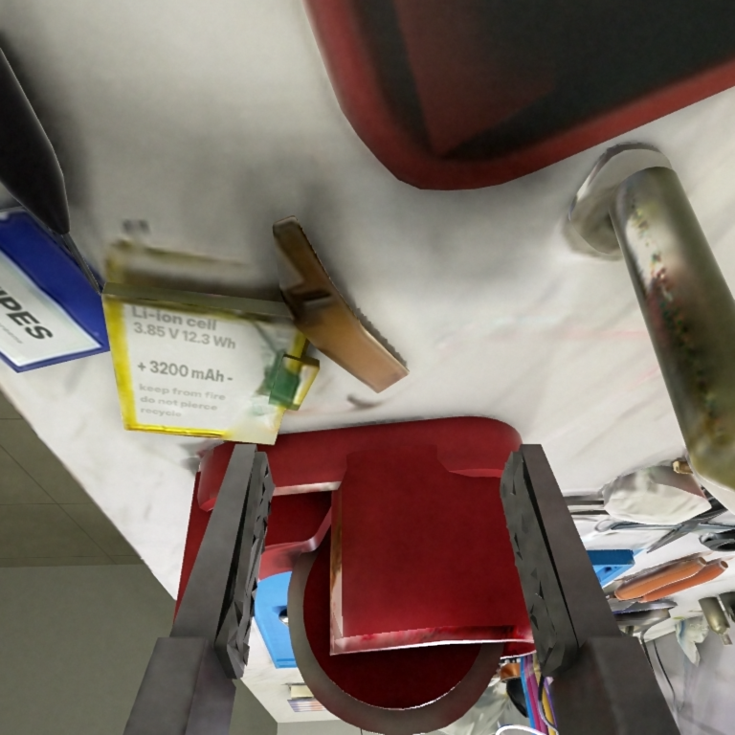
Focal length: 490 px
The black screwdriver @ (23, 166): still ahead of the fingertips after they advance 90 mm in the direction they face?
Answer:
no
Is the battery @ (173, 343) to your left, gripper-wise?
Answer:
yes
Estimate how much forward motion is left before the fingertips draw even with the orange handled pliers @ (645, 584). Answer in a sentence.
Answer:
Projected onto the approach axis, the distance from the fingertips to the orange handled pliers comes to 117 mm.
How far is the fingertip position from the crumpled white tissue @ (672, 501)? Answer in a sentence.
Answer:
The distance separating the crumpled white tissue @ (672, 501) from the fingertips is 228 mm.
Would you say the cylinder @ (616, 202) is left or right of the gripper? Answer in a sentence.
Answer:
The lateral correction needed for the cylinder is to the right.
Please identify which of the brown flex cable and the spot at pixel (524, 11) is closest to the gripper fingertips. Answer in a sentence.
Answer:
Of the brown flex cable and the spot at pixel (524, 11), the manipulator's fingertips sit nearer to the brown flex cable.
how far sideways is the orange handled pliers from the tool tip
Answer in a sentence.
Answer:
In the left-right direction, the orange handled pliers are displaced from the claw by 231 mm right.
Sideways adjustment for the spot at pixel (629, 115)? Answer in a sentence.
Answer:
The off-center distance of the spot at pixel (629, 115) from the gripper centerline is 59 mm right.
